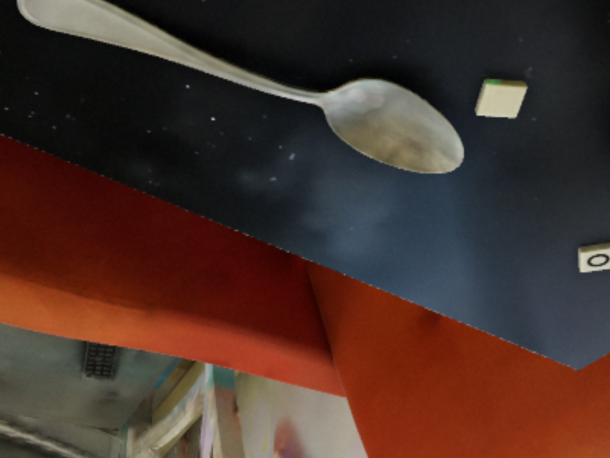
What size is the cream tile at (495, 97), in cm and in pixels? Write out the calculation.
Physical span ≈ 2.0 cm
Edges: (479, 96), (523, 99)
Span in the image = √((523 - 479)² + (99 - 96)²) = 44 px
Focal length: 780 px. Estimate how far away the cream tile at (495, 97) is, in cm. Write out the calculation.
Distance = focal length · physical span / span in the image = 780 · 2.0 / 44 = 35.5 cm
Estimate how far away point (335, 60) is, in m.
0.33
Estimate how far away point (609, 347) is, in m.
0.49
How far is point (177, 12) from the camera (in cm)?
31.3
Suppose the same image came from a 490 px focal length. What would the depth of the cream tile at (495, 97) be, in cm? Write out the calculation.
Distance = focal length · physical span / span in the image = 490 · 2.0 / 44 = 22.3 cm
